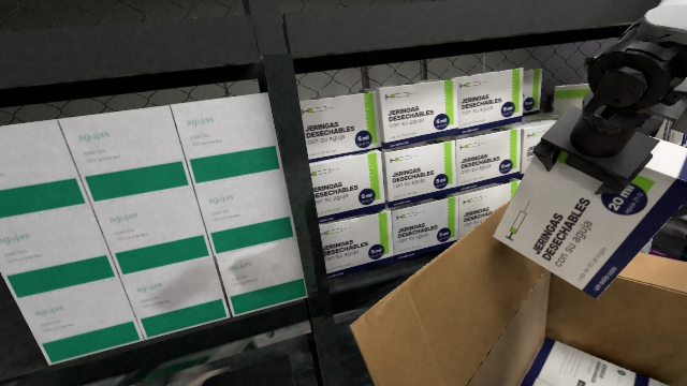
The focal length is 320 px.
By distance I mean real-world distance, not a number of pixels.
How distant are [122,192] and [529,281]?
868 mm

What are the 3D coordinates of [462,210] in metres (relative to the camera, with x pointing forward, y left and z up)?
(0.880, -0.329, -0.049)

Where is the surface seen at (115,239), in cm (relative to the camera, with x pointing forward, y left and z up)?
(63.4, 45.5, -9.3)

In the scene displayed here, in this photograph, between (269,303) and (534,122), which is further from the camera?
(534,122)

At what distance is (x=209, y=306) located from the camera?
0.722 metres

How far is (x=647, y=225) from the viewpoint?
43.3cm

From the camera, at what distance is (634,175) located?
0.383m

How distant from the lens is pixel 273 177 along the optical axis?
68.2 cm

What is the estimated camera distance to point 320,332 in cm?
80.0

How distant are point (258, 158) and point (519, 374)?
30.10 inches

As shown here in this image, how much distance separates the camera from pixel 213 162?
642 millimetres

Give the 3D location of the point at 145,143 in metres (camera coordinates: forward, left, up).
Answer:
(0.602, 0.376, 0.095)

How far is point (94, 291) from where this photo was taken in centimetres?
65.0

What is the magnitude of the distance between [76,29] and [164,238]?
39.2 centimetres

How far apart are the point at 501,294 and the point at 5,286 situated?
146.3 cm

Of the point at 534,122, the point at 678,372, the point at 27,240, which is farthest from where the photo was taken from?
the point at 534,122

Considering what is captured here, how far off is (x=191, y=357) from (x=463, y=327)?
23.18 inches

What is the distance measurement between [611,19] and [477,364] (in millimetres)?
873

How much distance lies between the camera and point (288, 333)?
29.94 inches

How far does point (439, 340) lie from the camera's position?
1.611 feet

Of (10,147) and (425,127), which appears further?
(425,127)

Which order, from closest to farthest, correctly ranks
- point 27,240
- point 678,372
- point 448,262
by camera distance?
point 448,262 < point 27,240 < point 678,372

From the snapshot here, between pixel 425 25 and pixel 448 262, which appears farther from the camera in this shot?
pixel 425 25
